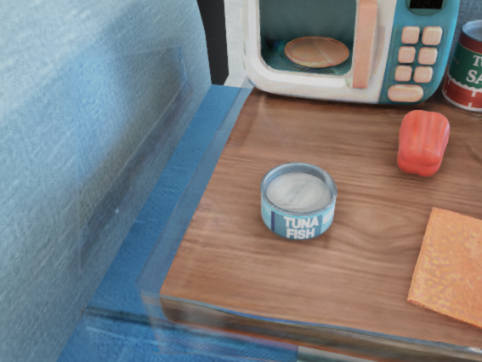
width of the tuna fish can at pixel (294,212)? 0.062 metres
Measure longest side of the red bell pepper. 0.063 metres
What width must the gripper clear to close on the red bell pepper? 0.044 metres
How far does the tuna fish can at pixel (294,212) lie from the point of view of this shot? 0.363 metres
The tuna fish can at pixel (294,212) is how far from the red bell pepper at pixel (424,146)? 0.147 metres
